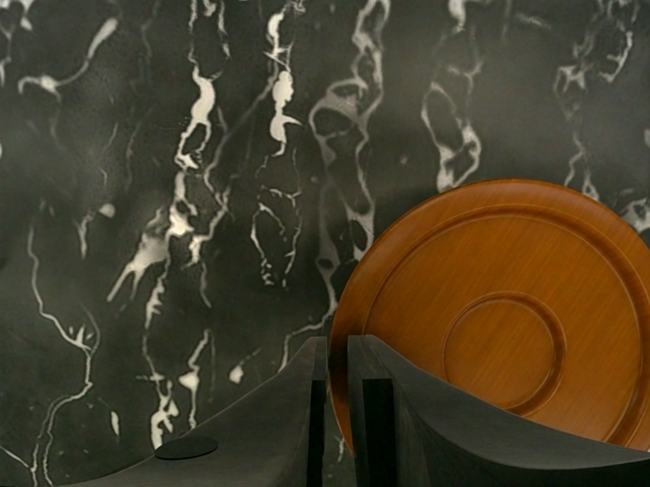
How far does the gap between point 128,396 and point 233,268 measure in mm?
76

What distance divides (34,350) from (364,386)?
176 mm

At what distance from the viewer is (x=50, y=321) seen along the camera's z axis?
0.582ft

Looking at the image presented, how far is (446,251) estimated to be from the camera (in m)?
0.122

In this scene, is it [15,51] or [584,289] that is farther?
[15,51]

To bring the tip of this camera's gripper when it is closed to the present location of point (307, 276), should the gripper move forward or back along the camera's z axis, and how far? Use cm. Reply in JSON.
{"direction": "forward", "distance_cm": 6.6}

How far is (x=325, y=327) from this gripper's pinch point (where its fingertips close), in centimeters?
6.9

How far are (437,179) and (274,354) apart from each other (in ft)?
0.346

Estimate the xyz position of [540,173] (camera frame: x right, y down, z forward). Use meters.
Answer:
(0.093, -0.030, 0.173)

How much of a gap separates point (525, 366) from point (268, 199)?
0.380 feet

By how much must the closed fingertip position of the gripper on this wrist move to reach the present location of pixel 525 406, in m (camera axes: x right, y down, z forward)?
(0.060, 0.030, 0.019)

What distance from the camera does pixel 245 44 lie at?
16.8 centimetres

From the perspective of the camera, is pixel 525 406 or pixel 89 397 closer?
pixel 525 406

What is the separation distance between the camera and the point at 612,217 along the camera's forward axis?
122 millimetres

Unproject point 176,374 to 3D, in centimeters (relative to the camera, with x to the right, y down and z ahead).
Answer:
(-6.7, 5.9, 18.0)

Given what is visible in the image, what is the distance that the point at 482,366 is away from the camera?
0.129 m

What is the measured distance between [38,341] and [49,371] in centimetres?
1.4

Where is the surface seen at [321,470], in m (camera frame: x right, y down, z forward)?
(-0.001, 0.039, 0.069)

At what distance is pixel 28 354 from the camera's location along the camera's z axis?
0.179m

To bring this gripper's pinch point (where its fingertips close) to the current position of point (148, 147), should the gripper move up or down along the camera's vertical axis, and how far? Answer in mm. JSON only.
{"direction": "up", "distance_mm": 64}

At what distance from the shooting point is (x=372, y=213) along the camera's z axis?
0.174 m

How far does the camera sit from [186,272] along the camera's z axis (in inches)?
6.93

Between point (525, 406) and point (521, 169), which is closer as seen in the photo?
point (525, 406)

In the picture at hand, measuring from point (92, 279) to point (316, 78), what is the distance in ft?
0.430

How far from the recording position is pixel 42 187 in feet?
0.566
